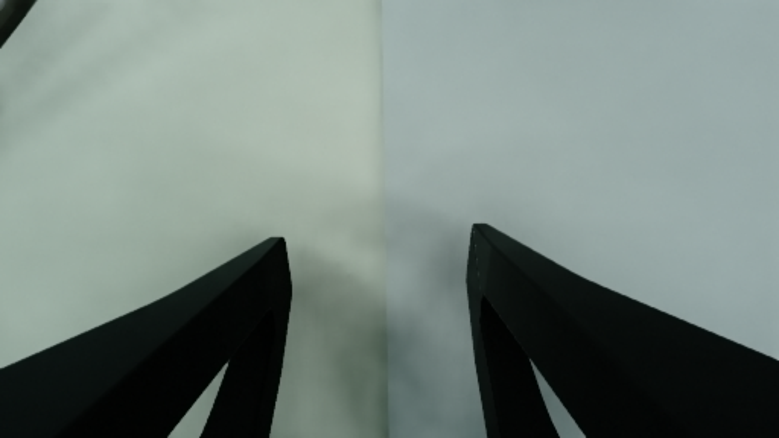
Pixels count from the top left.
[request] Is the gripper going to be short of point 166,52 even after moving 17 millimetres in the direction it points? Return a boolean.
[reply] True
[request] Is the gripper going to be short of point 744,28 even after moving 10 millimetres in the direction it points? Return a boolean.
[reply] True
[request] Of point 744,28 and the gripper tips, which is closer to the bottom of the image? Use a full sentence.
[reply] The gripper tips are closer to the bottom edge than point 744,28.
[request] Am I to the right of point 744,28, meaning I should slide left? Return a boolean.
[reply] False
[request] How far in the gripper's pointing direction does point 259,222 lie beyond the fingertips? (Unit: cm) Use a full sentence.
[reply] In the pointing direction, the distance still to close between the jaws and point 259,222 is 0.9 centimetres.
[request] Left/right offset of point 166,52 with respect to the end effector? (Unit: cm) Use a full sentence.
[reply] I need to move sideways to line up with point 166,52, and the move is 4.5 centimetres to the left.
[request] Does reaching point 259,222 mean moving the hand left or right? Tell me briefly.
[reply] To reach point 259,222, the hand has to go left.
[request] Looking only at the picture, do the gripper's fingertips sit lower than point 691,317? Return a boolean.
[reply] False.
